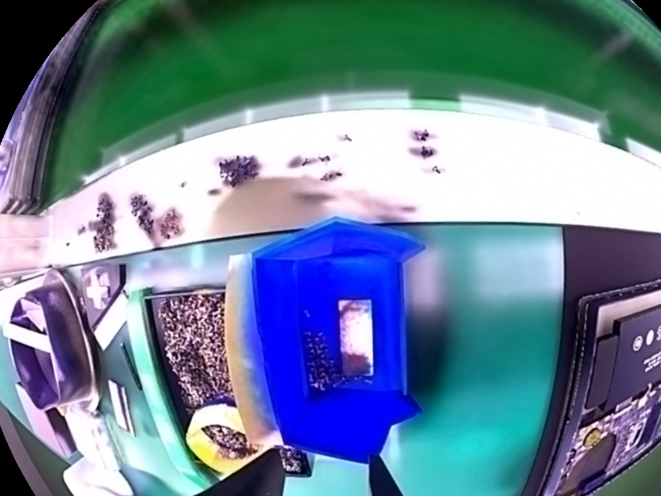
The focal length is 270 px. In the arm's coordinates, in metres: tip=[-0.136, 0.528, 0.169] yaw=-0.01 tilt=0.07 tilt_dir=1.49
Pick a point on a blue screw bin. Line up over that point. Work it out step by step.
Blue screw bin: pixel (264, 288)
Spot straight below the gripper: (343, 363)
Gap right in the picture ≈ -0.031 m
Gap up in the picture ≈ 0.050 m
Picture right, in the arm's axes = (cos(yaw), sin(yaw)) = (cos(-0.01), sin(-0.01)) = (1.000, -0.010)
Picture up, in the arm's axes = (-sin(yaw), cos(yaw)) = (0.010, 1.000)
Move = gap right × picture right + gap up × picture up = -0.031 × (1.000, -0.010) + 0.050 × (0.010, 1.000) = (-0.030, 0.050) m
New position = tip + move = (-0.136, 0.528) + (-0.030, 0.050) = (-0.166, 0.578) m
Length of the move = √((-0.030)² + 0.050²) = 0.058 m
Lined up to begin with (within 0.02 m)? 0.058 ≥ 0.02, so no
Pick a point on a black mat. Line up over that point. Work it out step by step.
Black mat: pixel (620, 252)
Spot straight below the gripper: (343, 363)
Gap right in the picture ≈ 0.234 m
Gap up in the picture ≈ 0.074 m
Picture right, in the arm's axes = (cos(yaw), sin(yaw)) = (cos(-0.01), sin(-0.01)) = (1.000, -0.010)
Picture up, in the arm's axes = (-sin(yaw), cos(yaw)) = (0.010, 1.000)
Move = gap right × picture right + gap up × picture up = 0.234 × (1.000, -0.010) + 0.074 × (0.010, 1.000) = (0.235, 0.072) m
New position = tip + move = (-0.136, 0.528) + (0.235, 0.072) = (0.099, 0.600) m
Length of the move = √(0.235² + 0.072²) = 0.246 m
Lined up to begin with (within 0.02 m)? 0.246 ≥ 0.02, so no
